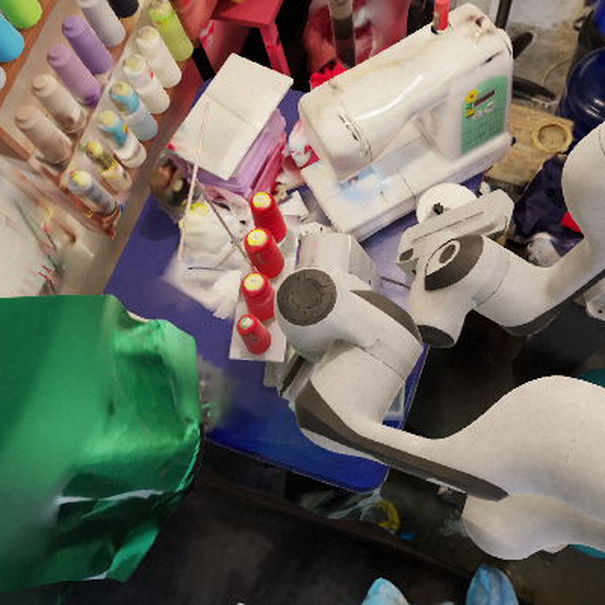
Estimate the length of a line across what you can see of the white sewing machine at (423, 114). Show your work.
Physical size ≈ 45.4 cm
Edge pixels: (306, 182), (512, 63)
Size in pixels = √((512 - 306)² + (182 - 63)²) = 238 px
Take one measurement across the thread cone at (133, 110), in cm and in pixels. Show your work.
Physical size ≈ 14.8 cm
Edge pixels: (115, 83), (151, 137)
Size in pixels = √((151 - 115)² + (137 - 83)²) = 65 px
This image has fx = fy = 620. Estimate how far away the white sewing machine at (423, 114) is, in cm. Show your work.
Distance from the camera = focal length × physical size / size in pixels = 620 × 45.4 / 238 = 118.3 cm
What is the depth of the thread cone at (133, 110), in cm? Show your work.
Distance from the camera = focal length × physical size / size in pixels = 620 × 14.8 / 65 = 141.2 cm
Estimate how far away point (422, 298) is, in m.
0.899
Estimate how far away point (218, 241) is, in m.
1.340
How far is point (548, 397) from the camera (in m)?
0.548
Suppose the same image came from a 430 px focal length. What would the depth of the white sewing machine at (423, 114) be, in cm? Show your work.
Distance from the camera = focal length × physical size / size in pixels = 430 × 45.4 / 238 = 82.0 cm
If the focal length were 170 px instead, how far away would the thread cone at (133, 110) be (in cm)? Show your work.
Distance from the camera = focal length × physical size / size in pixels = 170 × 14.8 / 65 = 38.7 cm
